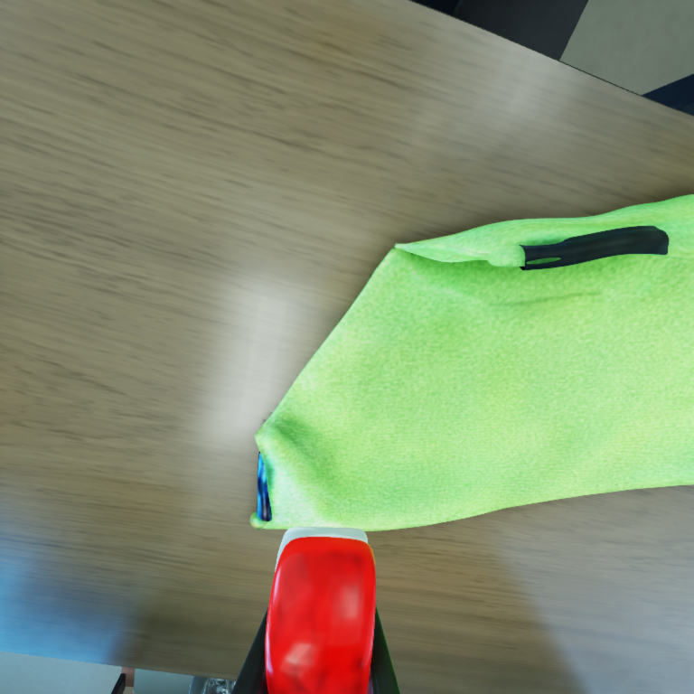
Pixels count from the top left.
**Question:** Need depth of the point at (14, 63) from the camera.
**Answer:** about 4.3 inches

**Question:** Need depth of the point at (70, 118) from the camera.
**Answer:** about 4.5 inches

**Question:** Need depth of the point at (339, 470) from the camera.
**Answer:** about 6.8 inches

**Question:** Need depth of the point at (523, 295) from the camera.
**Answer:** about 5.5 inches

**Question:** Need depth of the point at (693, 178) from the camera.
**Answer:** about 4.9 inches

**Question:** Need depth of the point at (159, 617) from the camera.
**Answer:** about 9.0 inches

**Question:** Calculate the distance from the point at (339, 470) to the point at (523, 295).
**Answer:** about 5.0 inches

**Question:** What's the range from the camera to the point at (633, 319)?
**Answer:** about 5.7 inches

